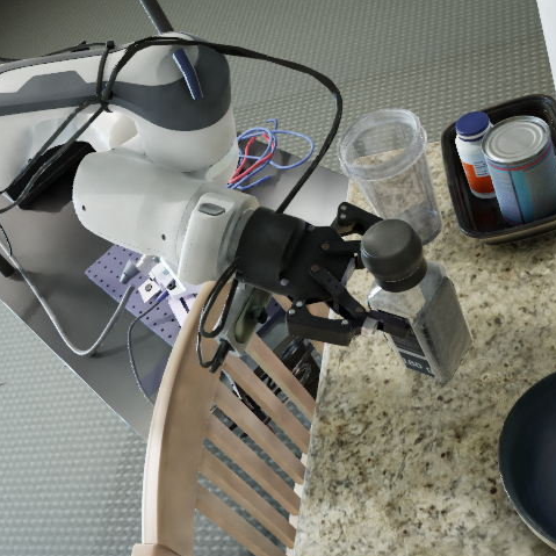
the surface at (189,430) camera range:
922 mm
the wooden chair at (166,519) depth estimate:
825 mm
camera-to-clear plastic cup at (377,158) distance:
1001 mm
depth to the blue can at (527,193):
910 mm
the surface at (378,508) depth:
811 mm
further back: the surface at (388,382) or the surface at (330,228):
the surface at (388,382)
